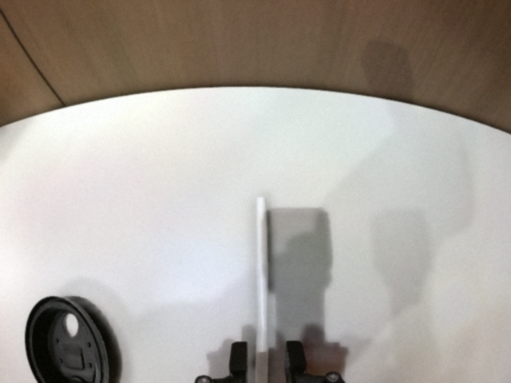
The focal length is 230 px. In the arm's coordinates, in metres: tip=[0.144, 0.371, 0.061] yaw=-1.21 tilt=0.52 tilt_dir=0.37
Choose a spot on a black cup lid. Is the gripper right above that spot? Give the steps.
Black cup lid: pixel (48, 339)
Going straight down, the gripper lands at: (264, 345)
Offset right in the picture ≈ -0.182 m
Offset up in the picture ≈ -0.033 m (as if seen from straight overhead; perspective puts the point's pixel above the landing spot)
Picture right, in the arm's axes = (cos(yaw), sin(yaw)) = (cos(-1.21), sin(-1.21)) = (0.353, -0.936)
Picture up, in the arm's axes = (-sin(yaw), cos(yaw)) = (0.936, 0.353)
Move = offset right × picture right + offset up × picture up = -0.182 × (0.353, -0.936) + (-0.033) × (0.936, 0.353) = (-0.095, 0.159) m
Goal = tip + move = (0.144, 0.371) + (-0.095, 0.159) = (0.049, 0.530) m
Distance to move = √((-0.095)² + 0.159²) = 0.185 m
Lined up (within 0.02 m)? 0.185 ≥ 0.02, so no
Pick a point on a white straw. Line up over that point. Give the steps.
White straw: pixel (260, 200)
Going straight down, the gripper lands at: (264, 345)
Offset right in the picture ≈ -0.003 m
Offset up in the picture ≈ 0.097 m
Picture right, in the arm's axes = (cos(yaw), sin(yaw)) = (cos(-1.21), sin(-1.21)) = (0.353, -0.936)
Picture up, in the arm's axes = (-sin(yaw), cos(yaw)) = (0.936, 0.353)
Move = offset right × picture right + offset up × picture up = -0.003 × (0.353, -0.936) + 0.097 × (0.936, 0.353) = (0.090, 0.037) m
Goal = tip + move = (0.144, 0.371) + (0.090, 0.037) = (0.234, 0.408) m
Distance to move = √(0.090² + 0.037²) = 0.097 m
Already lined up (within 0.02 m)? 0.097 ≥ 0.02, so no
